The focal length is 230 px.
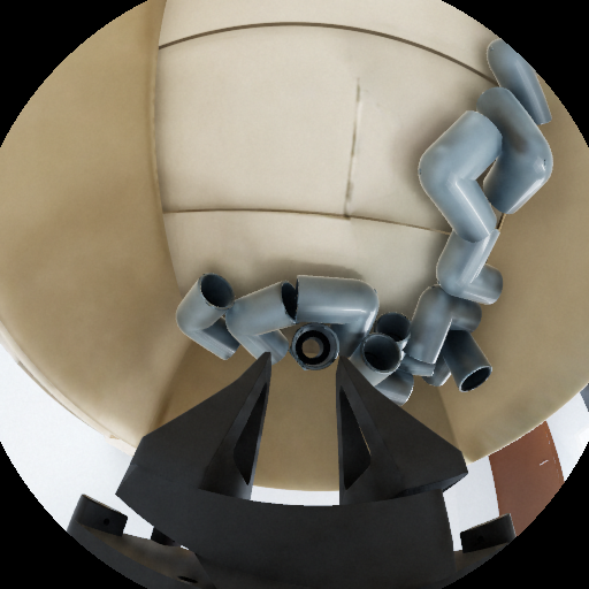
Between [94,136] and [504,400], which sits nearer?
[94,136]

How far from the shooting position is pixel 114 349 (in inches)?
3.31

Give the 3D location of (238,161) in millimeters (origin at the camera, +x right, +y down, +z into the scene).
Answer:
(-28, -66, 97)

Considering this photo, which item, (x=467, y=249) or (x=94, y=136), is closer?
(x=94, y=136)

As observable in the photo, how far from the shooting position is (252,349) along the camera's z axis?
136 millimetres

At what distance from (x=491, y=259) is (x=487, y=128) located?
88mm

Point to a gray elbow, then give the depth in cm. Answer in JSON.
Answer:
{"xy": [514, 182], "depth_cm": 5.6}

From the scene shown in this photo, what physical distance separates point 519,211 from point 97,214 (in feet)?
0.704

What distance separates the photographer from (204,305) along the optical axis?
11.5 cm

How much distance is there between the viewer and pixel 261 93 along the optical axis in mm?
75

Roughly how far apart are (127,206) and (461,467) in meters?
0.151

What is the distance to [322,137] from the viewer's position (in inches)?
3.46

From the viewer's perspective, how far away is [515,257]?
8.6 cm

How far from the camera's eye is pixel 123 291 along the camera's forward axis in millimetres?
89

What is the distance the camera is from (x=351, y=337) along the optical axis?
4.87 inches

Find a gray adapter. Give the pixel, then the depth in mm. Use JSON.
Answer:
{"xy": [324, 358], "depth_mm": 133}

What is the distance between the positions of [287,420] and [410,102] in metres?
0.190

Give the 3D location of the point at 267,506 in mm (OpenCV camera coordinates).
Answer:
(-5, 39, 28)
